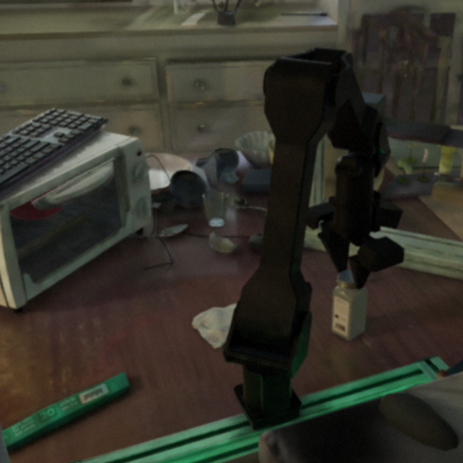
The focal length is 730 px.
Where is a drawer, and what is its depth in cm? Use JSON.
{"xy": [129, 80], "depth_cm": 264.7}
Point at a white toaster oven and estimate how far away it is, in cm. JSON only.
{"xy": [86, 210], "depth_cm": 128.8}
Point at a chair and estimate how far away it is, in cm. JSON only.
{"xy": [389, 19], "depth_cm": 270.5}
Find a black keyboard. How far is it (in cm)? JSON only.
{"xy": [19, 162], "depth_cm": 122.5}
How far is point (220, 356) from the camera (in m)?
1.140
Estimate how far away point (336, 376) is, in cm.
111.0
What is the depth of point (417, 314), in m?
1.263
